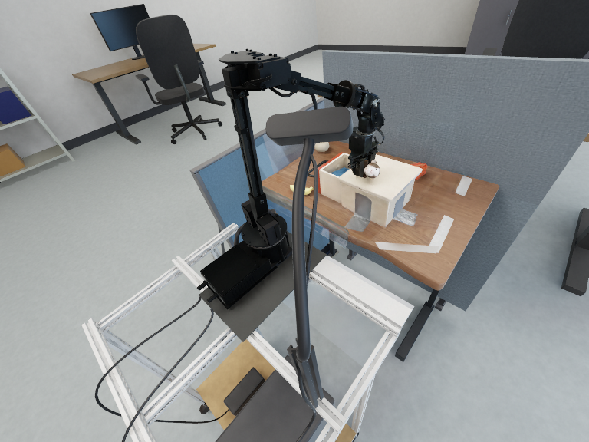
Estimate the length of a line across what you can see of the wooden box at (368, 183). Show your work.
Physical size ~ 20.1 cm
Endpoints: (343, 173), (409, 200)
Size in the image = sqrt((409 - 343)**2 + (200 - 173)**2) = 71 px
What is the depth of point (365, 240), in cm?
63.0
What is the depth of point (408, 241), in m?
0.611
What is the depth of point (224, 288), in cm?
49.2
